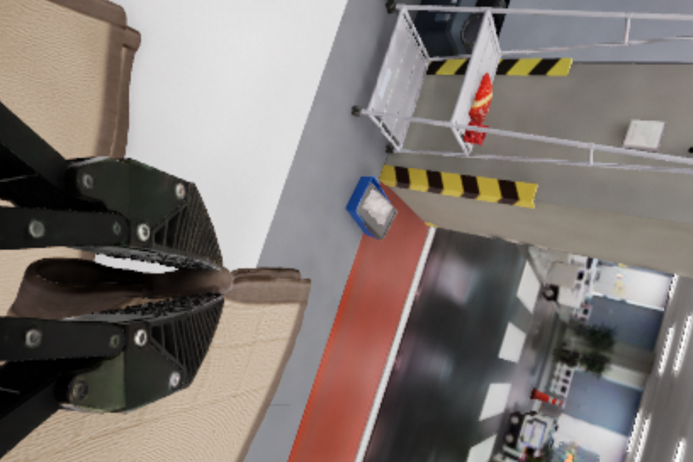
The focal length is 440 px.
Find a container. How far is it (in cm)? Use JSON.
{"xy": [374, 209], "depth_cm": 216.8}
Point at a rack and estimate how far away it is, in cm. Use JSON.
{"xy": [461, 119], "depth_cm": 188.2}
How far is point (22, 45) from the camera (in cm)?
30.8
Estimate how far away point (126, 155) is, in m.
0.404
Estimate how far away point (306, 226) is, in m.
1.903
